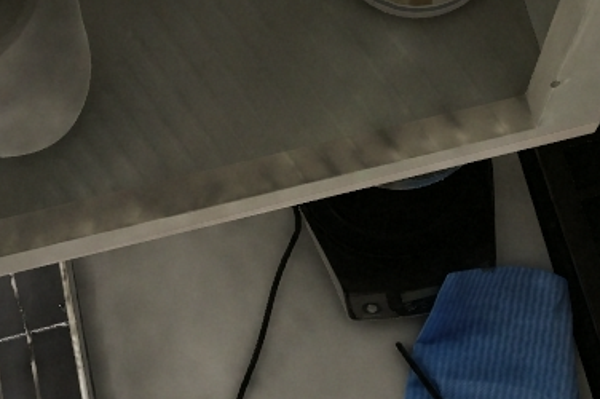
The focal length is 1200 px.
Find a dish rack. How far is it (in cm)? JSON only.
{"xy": [67, 278], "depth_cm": 97.7}
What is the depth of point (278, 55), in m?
0.64
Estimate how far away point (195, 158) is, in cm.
61.4
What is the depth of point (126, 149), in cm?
61.6
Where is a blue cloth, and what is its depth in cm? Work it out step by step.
Pixel: (509, 343)
Edges: (415, 343), (572, 343)
Apparent size = 572 − 415 = 157 px
True size ≈ 14.0 cm
Distance = focal length × true size / apparent size = 1200 × 14.0 / 157 = 107.0 cm
